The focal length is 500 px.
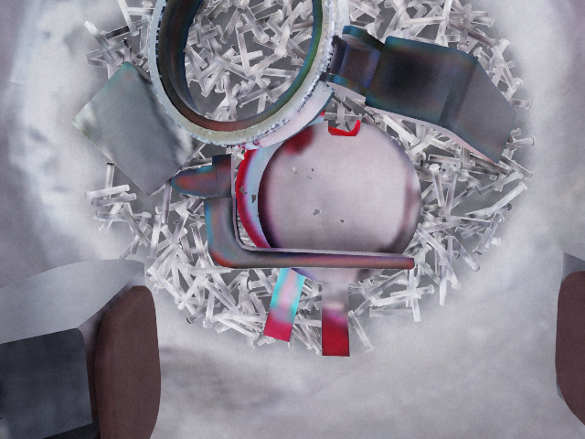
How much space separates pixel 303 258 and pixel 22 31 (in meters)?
0.123

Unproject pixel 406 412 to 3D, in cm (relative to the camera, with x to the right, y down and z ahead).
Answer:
(4.3, 7.4, 19.0)

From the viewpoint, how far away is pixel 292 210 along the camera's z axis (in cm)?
18.4

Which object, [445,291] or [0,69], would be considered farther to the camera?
[445,291]

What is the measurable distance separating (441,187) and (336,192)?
3.9 centimetres

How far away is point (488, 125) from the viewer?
159 millimetres

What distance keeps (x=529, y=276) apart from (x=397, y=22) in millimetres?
107

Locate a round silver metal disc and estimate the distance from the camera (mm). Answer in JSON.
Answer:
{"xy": [366, 191], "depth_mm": 184}

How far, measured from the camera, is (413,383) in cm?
19.5

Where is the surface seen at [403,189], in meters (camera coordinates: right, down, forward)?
(0.041, -0.011, 0.184)

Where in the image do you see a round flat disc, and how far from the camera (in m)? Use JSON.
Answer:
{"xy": [245, 177], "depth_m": 0.183}

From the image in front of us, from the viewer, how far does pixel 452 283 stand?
0.643 ft

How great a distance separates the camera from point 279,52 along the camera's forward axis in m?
0.175

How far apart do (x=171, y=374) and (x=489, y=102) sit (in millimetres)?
149

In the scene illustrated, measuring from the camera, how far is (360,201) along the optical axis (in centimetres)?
18.4

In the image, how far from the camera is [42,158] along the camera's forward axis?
18.3cm

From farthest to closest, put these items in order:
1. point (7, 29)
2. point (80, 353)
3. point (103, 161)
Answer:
1. point (103, 161)
2. point (7, 29)
3. point (80, 353)

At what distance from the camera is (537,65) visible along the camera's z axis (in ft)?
0.601

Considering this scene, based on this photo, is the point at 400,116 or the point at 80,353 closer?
the point at 80,353
